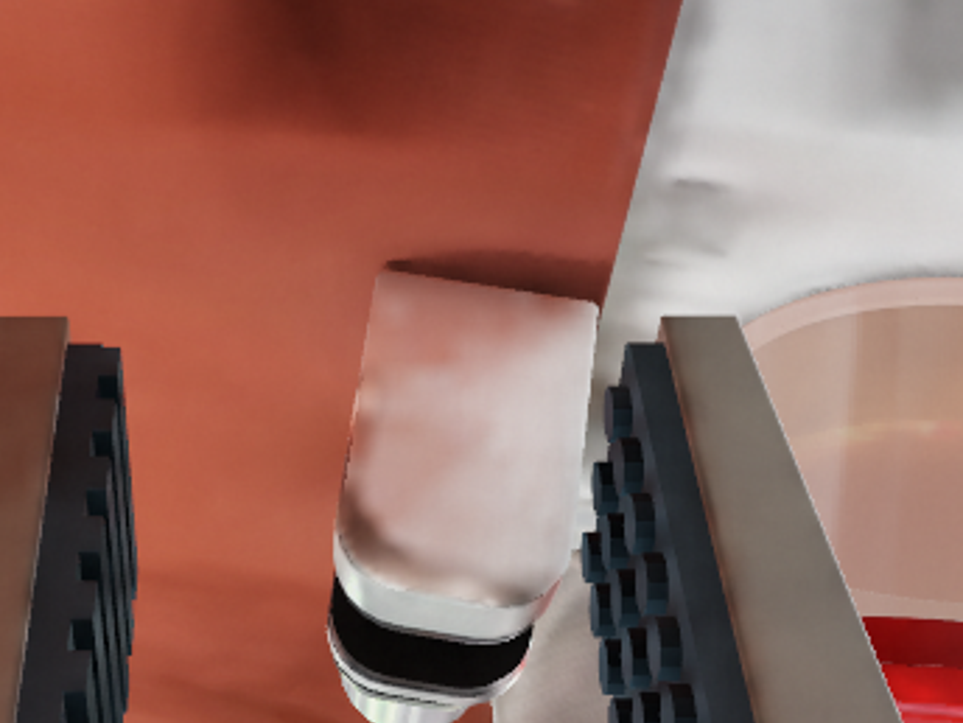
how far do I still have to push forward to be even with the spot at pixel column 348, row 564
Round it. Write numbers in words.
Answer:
one centimetre
